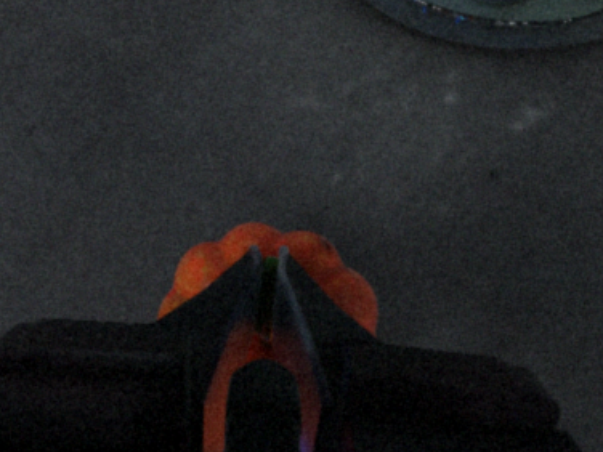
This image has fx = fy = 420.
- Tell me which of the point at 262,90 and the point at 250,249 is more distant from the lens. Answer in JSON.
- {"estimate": "point at 262,90"}
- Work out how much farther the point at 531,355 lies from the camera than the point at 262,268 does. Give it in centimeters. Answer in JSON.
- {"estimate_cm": 10.5}
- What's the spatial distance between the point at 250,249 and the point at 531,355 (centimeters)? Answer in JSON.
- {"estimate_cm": 16.5}
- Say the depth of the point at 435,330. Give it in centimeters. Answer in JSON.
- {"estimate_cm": 22.6}
